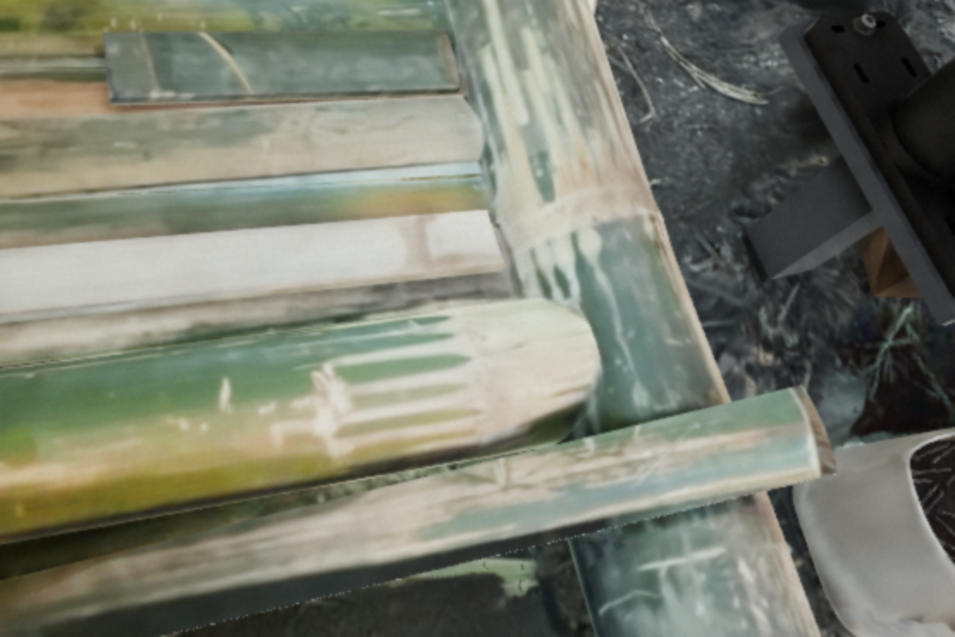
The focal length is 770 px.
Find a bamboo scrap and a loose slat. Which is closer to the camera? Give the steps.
Bamboo scrap: pixel (183, 74), depth ≈ 45.3 cm
Loose slat: pixel (699, 451), depth ≈ 38.8 cm
Comparison: 38.8 < 45.3
Closer to the camera: loose slat
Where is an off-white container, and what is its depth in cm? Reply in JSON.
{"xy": [881, 556], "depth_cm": 44.3}
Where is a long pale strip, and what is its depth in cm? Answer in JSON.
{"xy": [191, 257], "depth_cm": 41.2}
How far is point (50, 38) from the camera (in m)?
0.45
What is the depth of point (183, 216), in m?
0.43
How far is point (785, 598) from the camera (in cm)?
38.5
